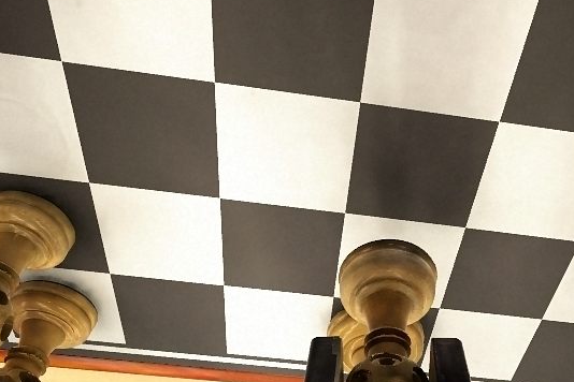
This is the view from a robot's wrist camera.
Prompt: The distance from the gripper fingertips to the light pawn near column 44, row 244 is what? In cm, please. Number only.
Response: 11.8

